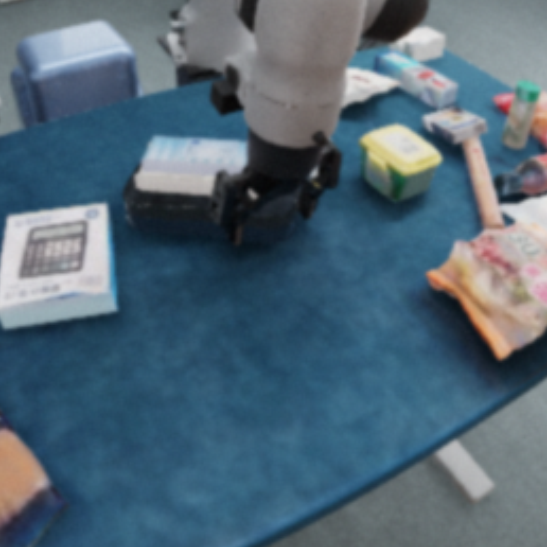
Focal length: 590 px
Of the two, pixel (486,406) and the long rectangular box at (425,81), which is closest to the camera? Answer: Of pixel (486,406) and the long rectangular box at (425,81), the camera is closer to pixel (486,406).
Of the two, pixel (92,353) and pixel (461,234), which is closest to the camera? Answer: Of pixel (92,353) and pixel (461,234), the camera is closer to pixel (92,353).
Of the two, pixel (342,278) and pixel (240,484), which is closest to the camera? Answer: Of pixel (342,278) and pixel (240,484), the camera is closer to pixel (240,484).
